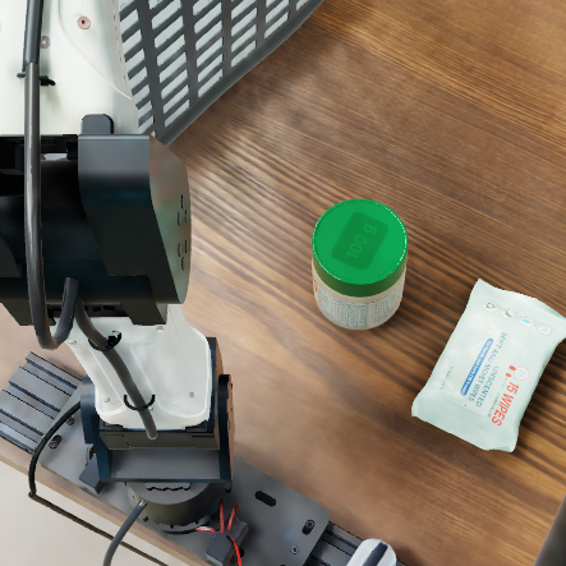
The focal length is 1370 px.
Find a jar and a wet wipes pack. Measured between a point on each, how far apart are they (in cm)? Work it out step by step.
Jar: at (367, 317), depth ≈ 97.8 cm
Wet wipes pack: at (495, 377), depth ≈ 96.5 cm
Gap across the image ≈ 10.0 cm
Depth gap = 97.8 - 96.5 = 1.3 cm
Straight-line distance = √(gap across the image² + depth gap²) = √(10.0² + 1.3²) = 10.1 cm
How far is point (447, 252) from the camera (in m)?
1.033
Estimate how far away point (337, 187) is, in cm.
105.4
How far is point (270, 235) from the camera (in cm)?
103.5
